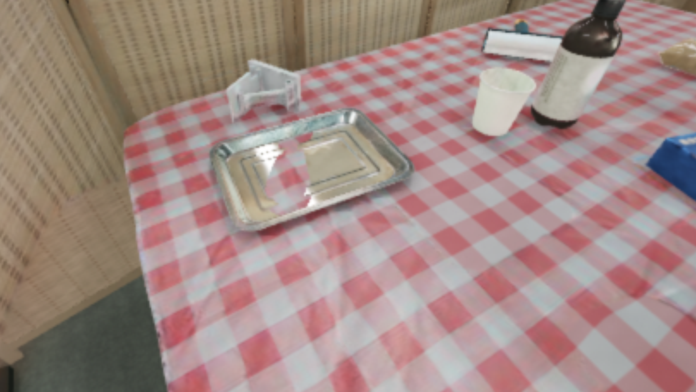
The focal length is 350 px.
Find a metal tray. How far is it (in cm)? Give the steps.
Position in the image: (239, 164)
Endpoints: (221, 191), (386, 136)
Size in pixels = sqrt((386 - 221)^2 + (191 - 136)^2) = 174 px
True size ≈ 25.0 cm
Depth = focal length * true size / size in pixels = 350 * 25.0 / 174 = 50.3 cm
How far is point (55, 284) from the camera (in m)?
0.975
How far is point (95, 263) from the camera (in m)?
1.028
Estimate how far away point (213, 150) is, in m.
0.514
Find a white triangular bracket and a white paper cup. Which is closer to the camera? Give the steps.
White triangular bracket: at (268, 79), depth ≈ 61.6 cm
White paper cup: at (497, 112), depth ≈ 52.1 cm
Depths: 52.1 < 61.6
Closer to the camera: white paper cup
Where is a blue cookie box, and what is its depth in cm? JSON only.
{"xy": [693, 169], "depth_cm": 43.8}
